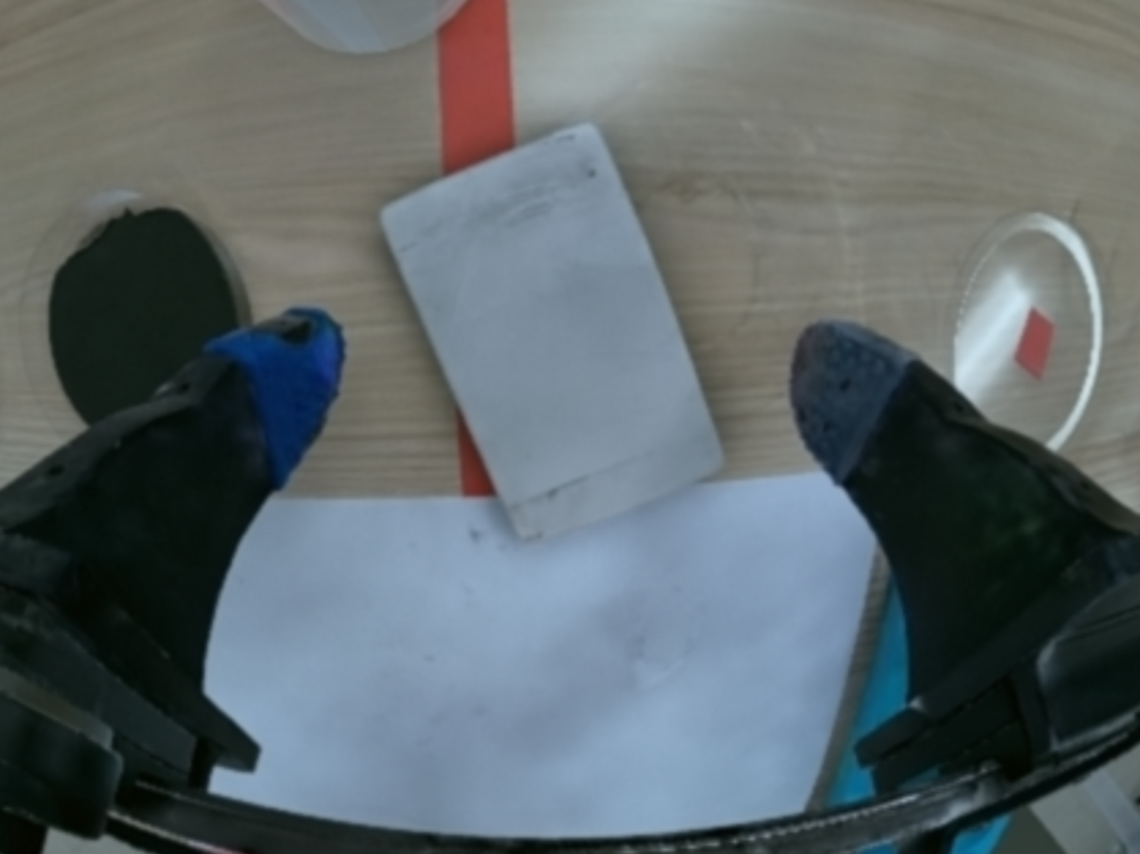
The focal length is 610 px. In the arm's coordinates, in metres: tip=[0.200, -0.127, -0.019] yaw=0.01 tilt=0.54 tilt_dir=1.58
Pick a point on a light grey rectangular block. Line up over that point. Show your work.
Light grey rectangular block: at (560, 271)
Spot straight below the gripper: (559, 305)
Gap right in the image ≈ 0.000 m
Gap up in the image ≈ 0.009 m
Image right, in the arm's axes = (cos(yaw), sin(yaw)) = (cos(0.01), sin(0.01)) = (1.000, 0.010)
Image up, in the arm's axes = (-sin(yaw), cos(yaw)) = (-0.010, 1.000)
Move = gap right × image right + gap up × image up = 0.000 × (1.000, 0.010) + 0.009 × (-0.010, 1.000) = (0.000, 0.009) m
Target = tip + move = (0.200, -0.127) + (0.000, 0.009) = (0.200, -0.118) m
Length of the move = √(0.000² + 0.009²) = 0.009 m
Lined up to begin with (within 0.02 m)? 0.009 < 0.02, so yes
